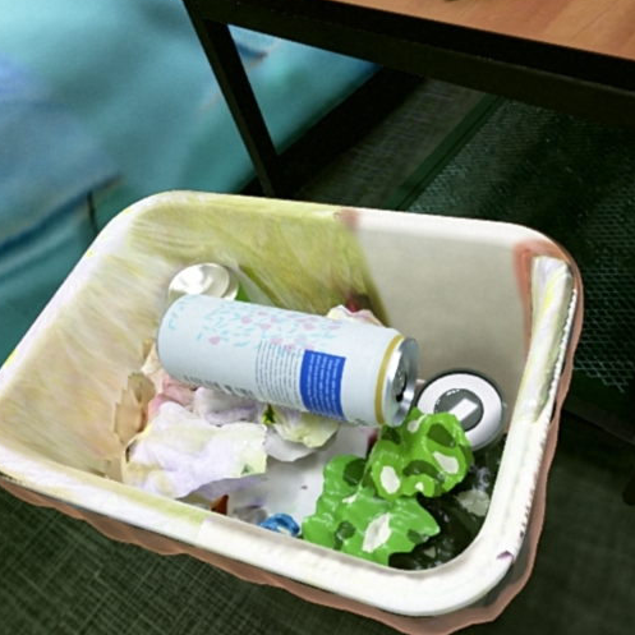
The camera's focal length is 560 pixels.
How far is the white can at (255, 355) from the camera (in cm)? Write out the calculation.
True span ~ 15.7 cm
Edges: (155, 337), (416, 384)
Span in the image = sqrt((416 - 155)**2 + (384 - 337)**2) = 265 px
Distance from the camera = focal length * true span / span in the image = 560 * 15.7 / 265 = 33.2 cm
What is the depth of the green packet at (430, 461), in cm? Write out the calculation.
True span ~ 5.8 cm
Edges: (378, 439), (464, 476)
Span in the image = sqrt((464 - 378)**2 + (476 - 439)**2) = 94 px
Distance from the camera = focal length * true span / span in the image = 560 * 5.8 / 94 = 34.6 cm
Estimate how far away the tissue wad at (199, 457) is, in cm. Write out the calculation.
True span ~ 8.6 cm
Edges: (129, 440), (269, 474)
Span in the image = sqrt((269 - 129)**2 + (474 - 440)**2) = 144 px
Distance from the camera = focal length * true span / span in the image = 560 * 8.6 / 144 = 33.4 cm
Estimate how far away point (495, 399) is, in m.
0.394
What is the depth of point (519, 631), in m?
0.566
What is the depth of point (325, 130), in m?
1.037
